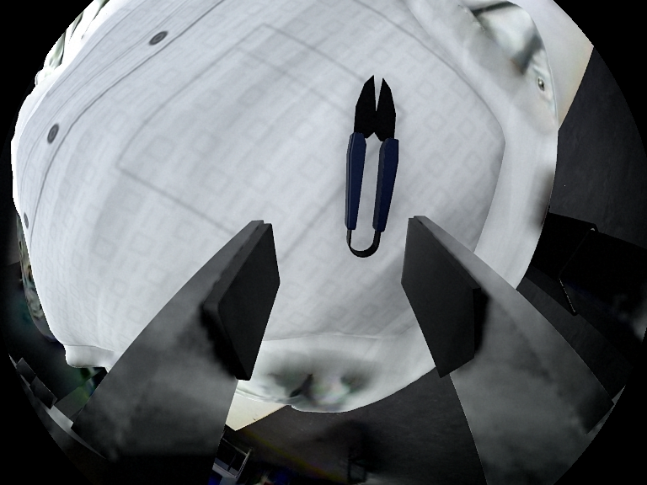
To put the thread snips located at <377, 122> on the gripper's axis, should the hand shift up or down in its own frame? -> up
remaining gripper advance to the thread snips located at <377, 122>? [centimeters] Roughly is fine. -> 7 cm
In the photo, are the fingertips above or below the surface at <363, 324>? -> above
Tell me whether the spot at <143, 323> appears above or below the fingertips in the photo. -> below
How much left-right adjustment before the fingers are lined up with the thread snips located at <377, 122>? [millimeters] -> right 23 mm
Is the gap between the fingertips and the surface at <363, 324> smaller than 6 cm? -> no
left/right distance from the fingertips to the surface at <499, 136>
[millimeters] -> right 118 mm
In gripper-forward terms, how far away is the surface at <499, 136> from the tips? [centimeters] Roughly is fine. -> 7 cm
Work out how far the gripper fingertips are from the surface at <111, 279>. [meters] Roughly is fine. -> 0.15 m
